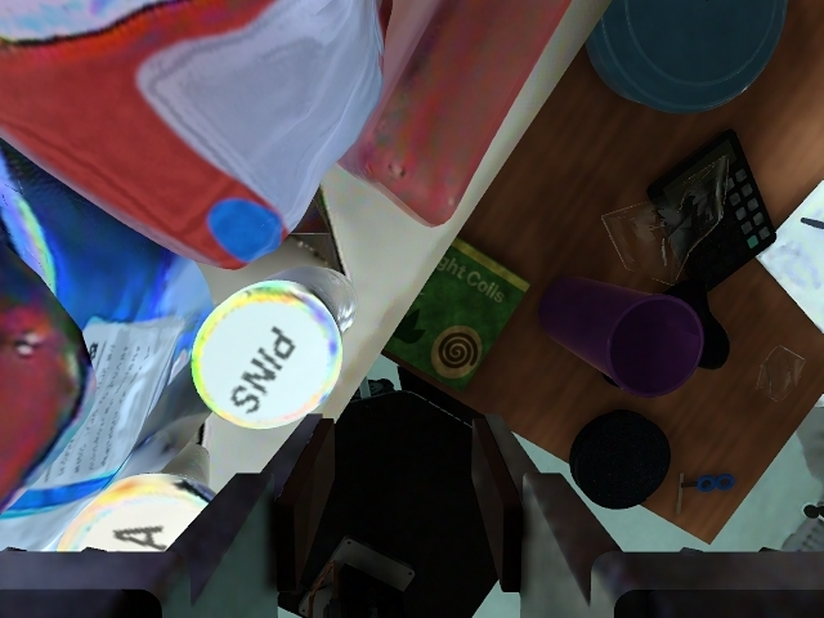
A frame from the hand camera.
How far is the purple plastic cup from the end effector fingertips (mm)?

Right now, the purple plastic cup is 374 mm from the gripper tips.

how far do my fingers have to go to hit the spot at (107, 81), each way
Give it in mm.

Expressed in the hand's own frame, the displacement to the spot at (107, 81) is 84 mm left, 95 mm up and 32 mm forward.

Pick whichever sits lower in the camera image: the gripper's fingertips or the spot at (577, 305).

The gripper's fingertips are lower in the camera image.

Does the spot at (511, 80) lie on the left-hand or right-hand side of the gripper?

The side of the gripper that the spot at (511, 80) is on is the right.

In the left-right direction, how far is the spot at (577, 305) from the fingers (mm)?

The lateral offset of the spot at (577, 305) from the gripper fingertips is 163 mm right.

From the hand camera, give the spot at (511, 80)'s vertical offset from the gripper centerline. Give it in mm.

In the eye-in-hand camera, the up/down gap between the gripper's aim and the spot at (511, 80) is 122 mm up.

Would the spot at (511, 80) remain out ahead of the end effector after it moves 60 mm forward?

Yes

